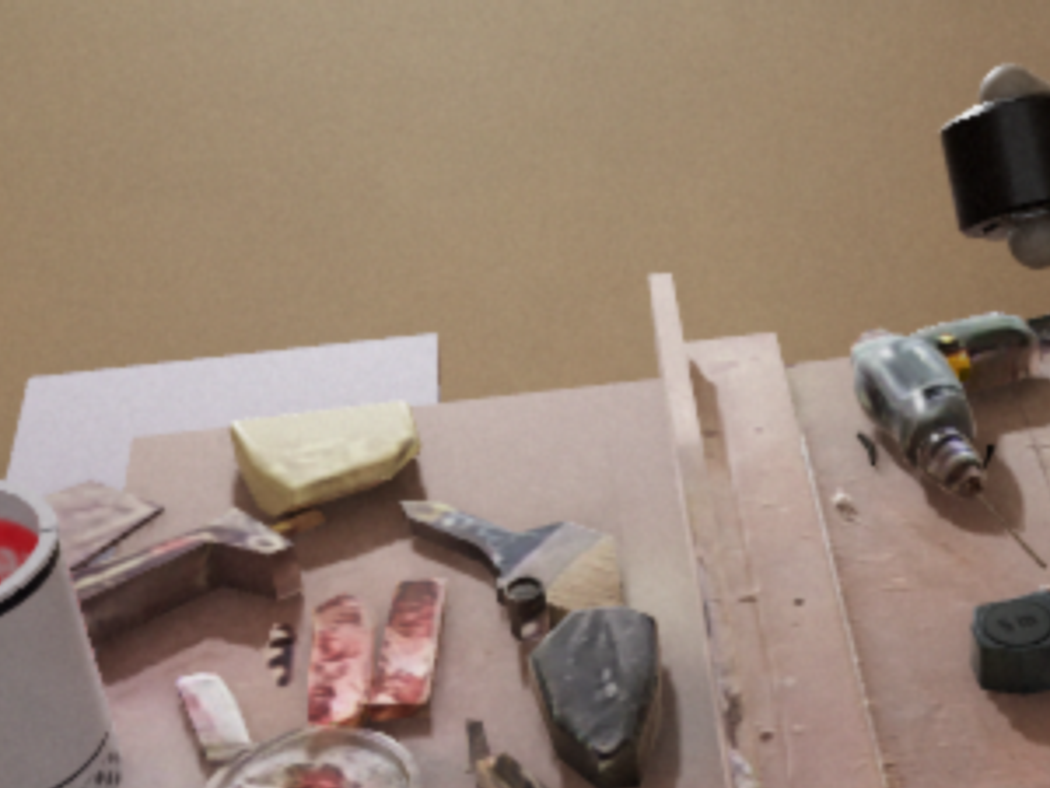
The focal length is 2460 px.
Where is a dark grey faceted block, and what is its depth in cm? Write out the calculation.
Location: (614, 681)
Edges: (535, 698), (660, 698)
Size in pixels = 660 - 535 = 125 px
Actual size ≈ 8.9 cm
Depth = focal length × actual size / size in pixels = 2460 × 8.9 / 125 = 175.2 cm
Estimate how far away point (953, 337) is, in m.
2.072
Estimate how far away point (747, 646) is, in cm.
181.3
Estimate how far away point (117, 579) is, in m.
1.855
